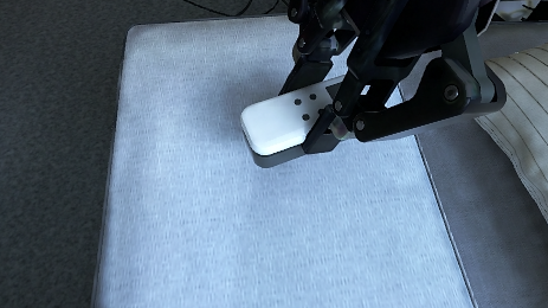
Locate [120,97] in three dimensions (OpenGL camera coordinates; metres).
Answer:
(-0.123, 0.045, -0.298)

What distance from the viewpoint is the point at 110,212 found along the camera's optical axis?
9.69 inches

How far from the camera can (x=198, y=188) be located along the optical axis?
251mm

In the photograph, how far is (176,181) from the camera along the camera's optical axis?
254 millimetres

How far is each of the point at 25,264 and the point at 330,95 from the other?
2.431ft

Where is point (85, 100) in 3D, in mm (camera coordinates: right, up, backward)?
(-454, 131, -899)

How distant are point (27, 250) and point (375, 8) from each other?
0.81 metres

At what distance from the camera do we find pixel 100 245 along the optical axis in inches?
9.24

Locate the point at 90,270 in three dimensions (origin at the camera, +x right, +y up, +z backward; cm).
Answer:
(-34.5, -22.0, -70.2)

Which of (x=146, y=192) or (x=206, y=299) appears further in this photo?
(x=146, y=192)

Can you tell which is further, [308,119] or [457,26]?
[308,119]

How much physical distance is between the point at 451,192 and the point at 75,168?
757 millimetres

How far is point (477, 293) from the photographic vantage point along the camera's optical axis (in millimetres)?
309

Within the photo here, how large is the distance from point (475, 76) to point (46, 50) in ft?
3.63

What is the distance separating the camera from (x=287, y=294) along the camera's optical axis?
0.22 metres

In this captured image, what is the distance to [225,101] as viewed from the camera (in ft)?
0.95

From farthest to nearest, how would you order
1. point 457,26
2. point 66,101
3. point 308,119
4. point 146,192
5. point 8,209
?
point 66,101 → point 8,209 → point 146,192 → point 308,119 → point 457,26

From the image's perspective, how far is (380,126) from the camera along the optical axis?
15.9cm

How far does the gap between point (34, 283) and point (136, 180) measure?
1.961ft

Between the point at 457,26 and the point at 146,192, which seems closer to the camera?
the point at 457,26

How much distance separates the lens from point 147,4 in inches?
42.21

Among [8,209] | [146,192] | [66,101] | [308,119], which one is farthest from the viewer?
[66,101]

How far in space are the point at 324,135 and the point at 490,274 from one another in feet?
0.74
